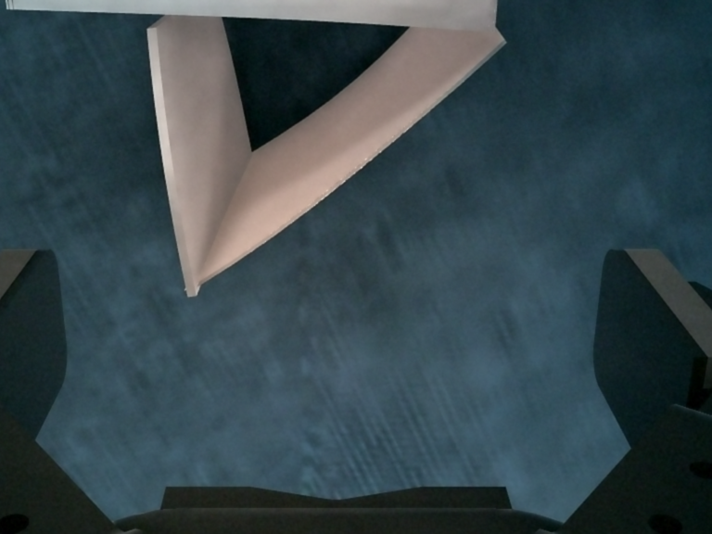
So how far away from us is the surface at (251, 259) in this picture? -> 195 millimetres.
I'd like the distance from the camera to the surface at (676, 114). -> 184 millimetres.
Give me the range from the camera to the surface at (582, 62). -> 180 millimetres.
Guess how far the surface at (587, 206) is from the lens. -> 191 millimetres.
